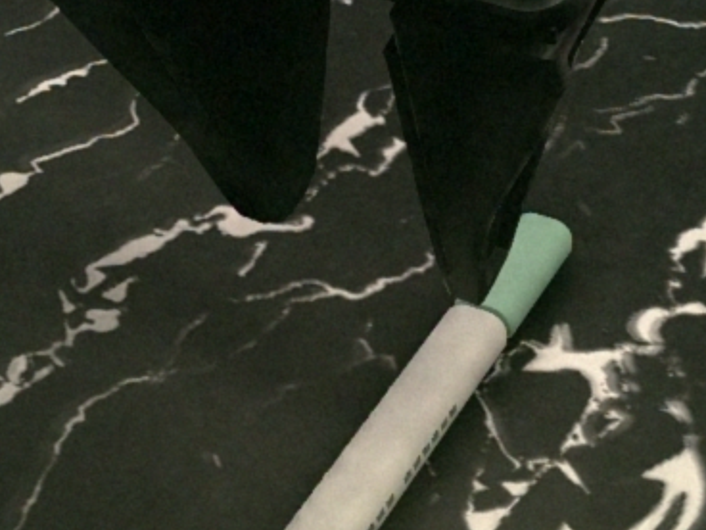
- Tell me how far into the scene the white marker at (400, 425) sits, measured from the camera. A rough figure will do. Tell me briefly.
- 29 cm or so.
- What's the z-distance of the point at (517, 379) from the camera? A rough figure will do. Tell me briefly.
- Maybe 31 cm.
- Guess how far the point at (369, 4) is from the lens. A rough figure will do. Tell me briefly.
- Approximately 41 cm.
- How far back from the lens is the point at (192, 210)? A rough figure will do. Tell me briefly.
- 35 cm.
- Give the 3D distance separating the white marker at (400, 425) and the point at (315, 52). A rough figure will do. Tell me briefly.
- Best guess: 7 cm.
